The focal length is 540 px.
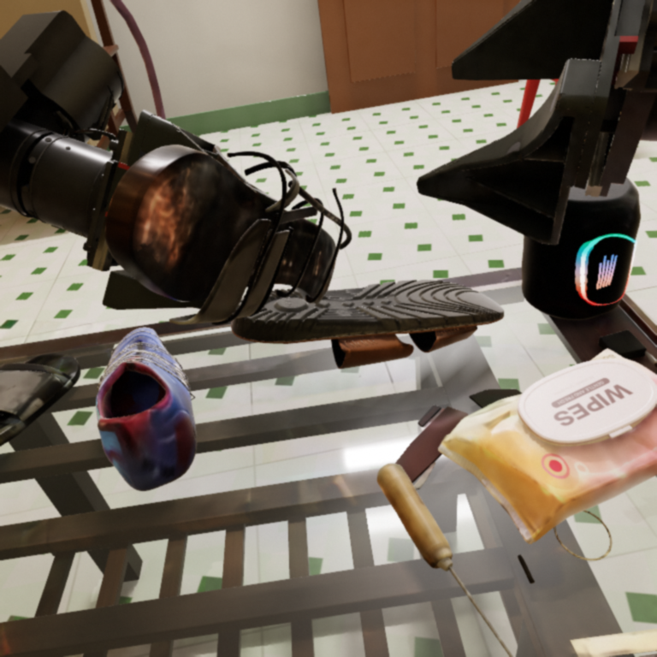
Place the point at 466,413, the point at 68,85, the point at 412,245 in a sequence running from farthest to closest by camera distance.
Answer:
the point at 412,245 → the point at 466,413 → the point at 68,85

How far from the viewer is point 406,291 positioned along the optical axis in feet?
1.840

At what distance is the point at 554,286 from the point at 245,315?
359 millimetres

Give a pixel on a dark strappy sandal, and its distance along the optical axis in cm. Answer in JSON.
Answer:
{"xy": [188, 218], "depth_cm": 24.0}

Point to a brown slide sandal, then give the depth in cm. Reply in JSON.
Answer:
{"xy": [291, 318], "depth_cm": 49.6}

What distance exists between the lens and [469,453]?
40.6cm

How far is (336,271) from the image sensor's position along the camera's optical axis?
1.535 m

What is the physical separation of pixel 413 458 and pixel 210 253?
25.9cm

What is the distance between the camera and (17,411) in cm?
52.4

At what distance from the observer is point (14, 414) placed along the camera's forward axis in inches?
20.57

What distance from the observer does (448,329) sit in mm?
509

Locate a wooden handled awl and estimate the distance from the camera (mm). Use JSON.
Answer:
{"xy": [404, 502], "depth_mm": 390}

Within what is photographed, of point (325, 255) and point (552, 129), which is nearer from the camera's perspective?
point (552, 129)

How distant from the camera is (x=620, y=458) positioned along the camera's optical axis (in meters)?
0.370

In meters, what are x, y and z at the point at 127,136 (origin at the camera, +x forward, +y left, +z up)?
(0.301, 0.111, 0.106)

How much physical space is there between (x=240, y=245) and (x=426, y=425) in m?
0.281

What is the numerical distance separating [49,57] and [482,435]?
385 mm

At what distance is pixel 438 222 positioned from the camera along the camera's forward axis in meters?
1.690

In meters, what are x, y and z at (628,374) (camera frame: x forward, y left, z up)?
(0.404, -0.223, -0.034)

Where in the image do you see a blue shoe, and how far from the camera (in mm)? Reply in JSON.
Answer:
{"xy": [132, 377], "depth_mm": 558}

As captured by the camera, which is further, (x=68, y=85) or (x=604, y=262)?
(x=604, y=262)
